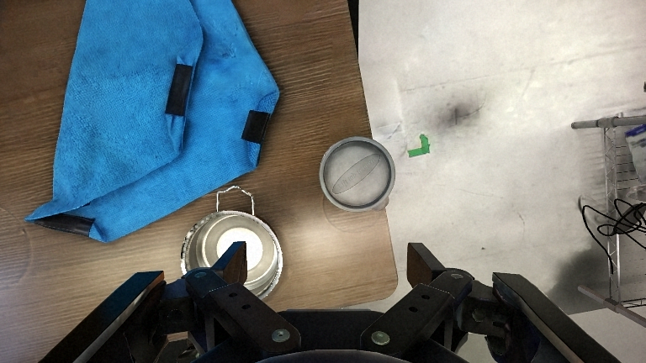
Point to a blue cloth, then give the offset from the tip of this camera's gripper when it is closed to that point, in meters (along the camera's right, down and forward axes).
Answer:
(143, 62), offset (-0.177, -0.158, 0.119)

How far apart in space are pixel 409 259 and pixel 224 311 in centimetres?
10.3

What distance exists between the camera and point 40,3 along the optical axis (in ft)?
0.97

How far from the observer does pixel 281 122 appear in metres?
0.31

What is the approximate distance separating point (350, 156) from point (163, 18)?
22.6 cm

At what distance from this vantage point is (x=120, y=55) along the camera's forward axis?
0.30 m

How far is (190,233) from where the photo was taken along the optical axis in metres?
0.29

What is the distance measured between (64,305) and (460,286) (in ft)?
1.35

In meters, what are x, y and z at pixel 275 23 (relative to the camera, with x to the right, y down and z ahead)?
(-0.047, -0.157, 0.300)

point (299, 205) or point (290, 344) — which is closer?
point (290, 344)

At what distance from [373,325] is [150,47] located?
327 millimetres

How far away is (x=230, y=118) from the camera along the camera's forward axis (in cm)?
30.8

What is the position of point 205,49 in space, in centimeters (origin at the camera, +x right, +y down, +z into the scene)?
(-11.6, -13.0, 30.0)

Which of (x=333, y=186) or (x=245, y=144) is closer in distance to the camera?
(x=333, y=186)

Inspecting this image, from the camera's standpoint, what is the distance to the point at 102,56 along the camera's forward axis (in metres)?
0.29

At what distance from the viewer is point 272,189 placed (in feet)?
1.05

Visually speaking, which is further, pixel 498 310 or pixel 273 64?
pixel 273 64

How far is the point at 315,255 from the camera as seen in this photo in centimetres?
32.8
